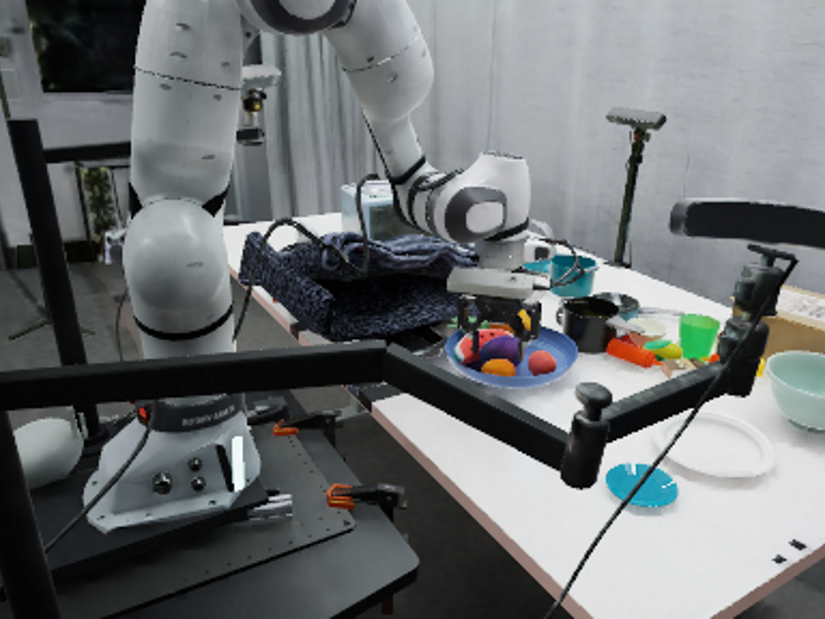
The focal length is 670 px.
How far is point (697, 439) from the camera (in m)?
1.04
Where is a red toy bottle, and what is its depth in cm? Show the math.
Location: (630, 355)
Opposite edges: (608, 345), (661, 365)
Size in pixels = √((661 − 608)² + (365 − 345)²) = 57 px
Real size ≈ 10.7 cm
Depth = focal length × real size / size in pixels = 670 × 10.7 / 57 = 125.8 cm
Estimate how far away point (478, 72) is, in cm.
250.6
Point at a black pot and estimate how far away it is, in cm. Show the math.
Location: (591, 336)
Opposite edges: (563, 325), (637, 325)
Size in pixels = 637 − 563 = 74 px
Real size ≈ 14.3 cm
Depth = focal length × real size / size in pixels = 670 × 14.3 / 74 = 129.5 cm
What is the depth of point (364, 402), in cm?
115.8
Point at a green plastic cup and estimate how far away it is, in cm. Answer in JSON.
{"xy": [703, 338], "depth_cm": 125.8}
